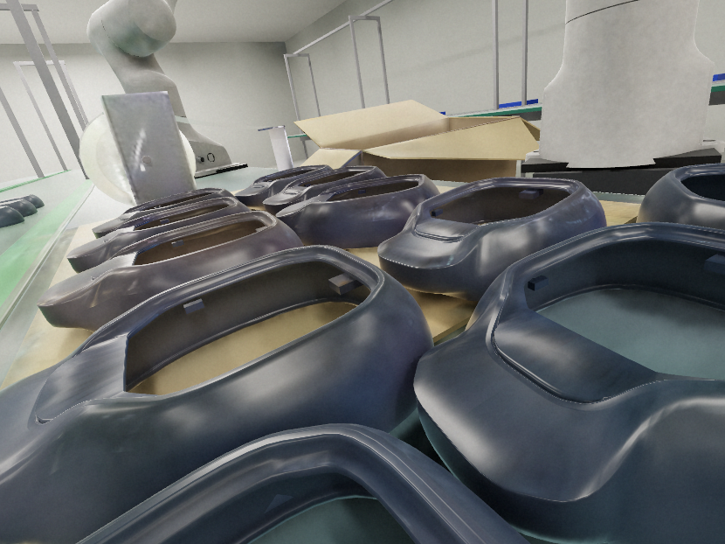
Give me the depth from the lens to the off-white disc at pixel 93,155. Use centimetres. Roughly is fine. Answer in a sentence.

That's 36 centimetres.

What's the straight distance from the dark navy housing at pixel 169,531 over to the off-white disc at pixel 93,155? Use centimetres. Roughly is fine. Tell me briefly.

Around 41 centimetres.

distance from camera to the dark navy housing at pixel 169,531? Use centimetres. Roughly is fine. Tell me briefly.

Close to 5 centimetres.

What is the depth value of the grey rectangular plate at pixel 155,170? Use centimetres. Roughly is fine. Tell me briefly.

39 centimetres from the camera.

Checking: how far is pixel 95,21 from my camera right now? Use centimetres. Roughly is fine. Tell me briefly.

Approximately 80 centimetres.

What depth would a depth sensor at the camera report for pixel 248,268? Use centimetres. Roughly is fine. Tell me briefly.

Maybe 14 centimetres.

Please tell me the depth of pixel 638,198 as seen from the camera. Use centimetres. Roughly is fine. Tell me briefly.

Close to 24 centimetres.

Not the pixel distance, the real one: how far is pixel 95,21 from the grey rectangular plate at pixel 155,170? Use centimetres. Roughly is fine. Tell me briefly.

Roughly 70 centimetres in a straight line.

